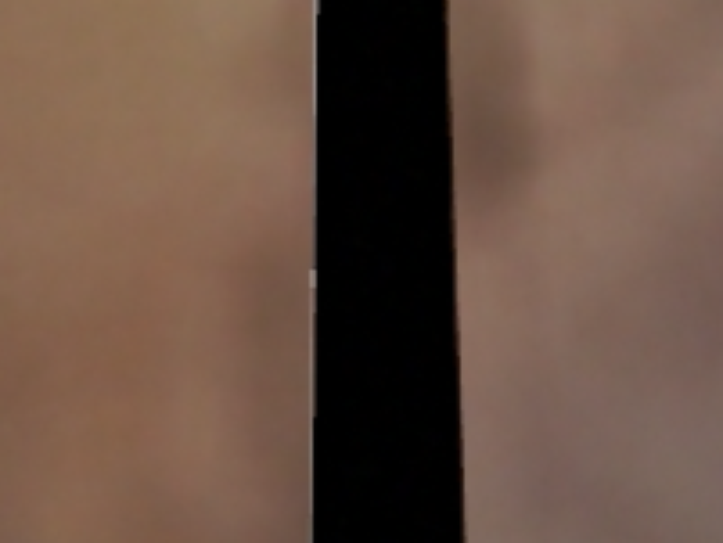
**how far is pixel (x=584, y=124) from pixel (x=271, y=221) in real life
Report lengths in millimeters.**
9 mm

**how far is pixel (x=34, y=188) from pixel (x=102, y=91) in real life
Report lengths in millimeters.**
4 mm

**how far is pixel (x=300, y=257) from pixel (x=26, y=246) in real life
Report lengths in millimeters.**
7 mm

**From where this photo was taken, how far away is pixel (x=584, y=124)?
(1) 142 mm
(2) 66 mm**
2

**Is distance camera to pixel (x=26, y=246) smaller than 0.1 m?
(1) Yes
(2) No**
1

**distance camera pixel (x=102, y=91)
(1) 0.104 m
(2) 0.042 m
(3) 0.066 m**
3

